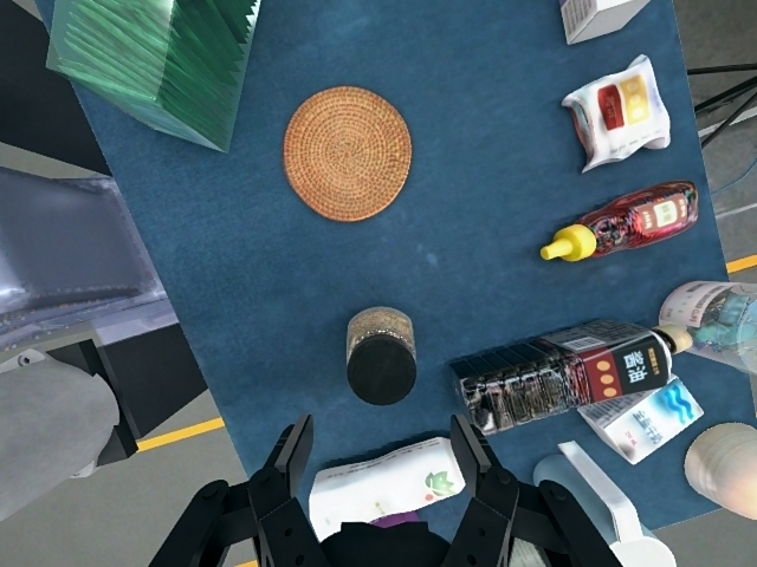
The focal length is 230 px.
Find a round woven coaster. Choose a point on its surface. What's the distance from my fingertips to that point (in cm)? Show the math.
Where the fingertips would meet: pixel (381, 421), depth ≈ 14.8 cm
Round woven coaster: pixel (361, 162), depth ≈ 28.2 cm
Ahead = object depth − fingertip depth = 28.2 − 14.8 = 13.4 cm
Right of the fingertips ≈ -2.3 cm
Down from the fingertips ≈ -23.8 cm
Total distance = √(ahead² + right² + down²) = √(13.4² + (-2.3)² + (-23.8)²) = 27.4 cm
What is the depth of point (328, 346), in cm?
31.0
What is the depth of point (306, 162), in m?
0.281
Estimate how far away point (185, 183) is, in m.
0.289
